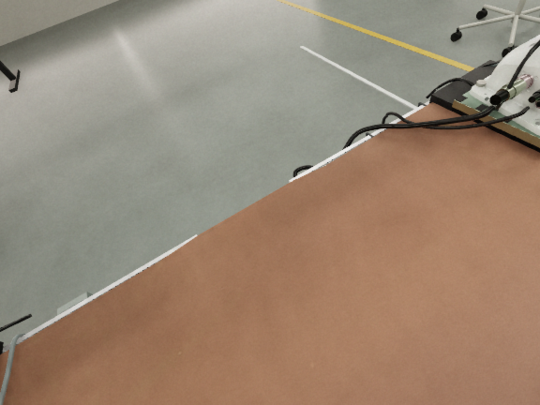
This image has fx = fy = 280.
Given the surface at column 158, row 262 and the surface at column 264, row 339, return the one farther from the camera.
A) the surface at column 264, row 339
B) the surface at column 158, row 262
B

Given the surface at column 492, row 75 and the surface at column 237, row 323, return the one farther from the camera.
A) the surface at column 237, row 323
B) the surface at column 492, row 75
B

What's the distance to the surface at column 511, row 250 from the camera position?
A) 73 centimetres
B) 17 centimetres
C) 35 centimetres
C

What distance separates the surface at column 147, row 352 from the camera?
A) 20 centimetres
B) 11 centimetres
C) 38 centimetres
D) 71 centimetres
C

